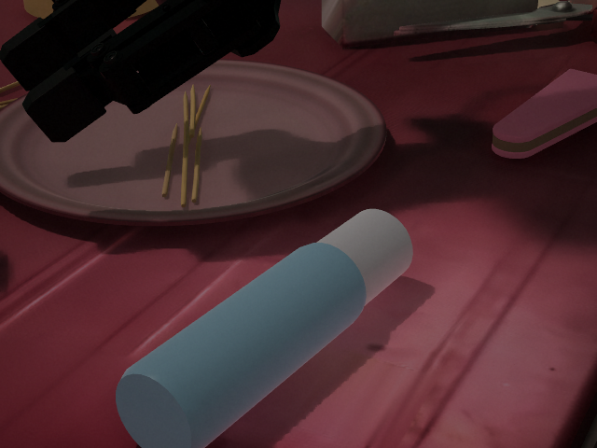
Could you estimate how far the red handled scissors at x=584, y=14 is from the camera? 533 millimetres
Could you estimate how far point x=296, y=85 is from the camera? 471 millimetres
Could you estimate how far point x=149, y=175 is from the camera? 403 millimetres
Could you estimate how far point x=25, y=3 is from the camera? 589 millimetres
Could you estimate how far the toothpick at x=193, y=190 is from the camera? 387 millimetres
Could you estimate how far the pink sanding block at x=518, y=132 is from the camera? 416 millimetres
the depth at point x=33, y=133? 435 millimetres
